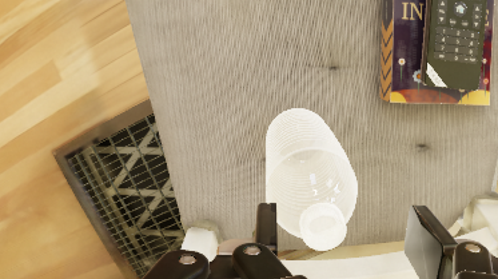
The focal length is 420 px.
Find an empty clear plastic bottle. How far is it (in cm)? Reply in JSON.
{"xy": [315, 162], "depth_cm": 26.8}
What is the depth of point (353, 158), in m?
0.43
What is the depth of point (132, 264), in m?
1.03
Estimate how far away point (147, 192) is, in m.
0.97
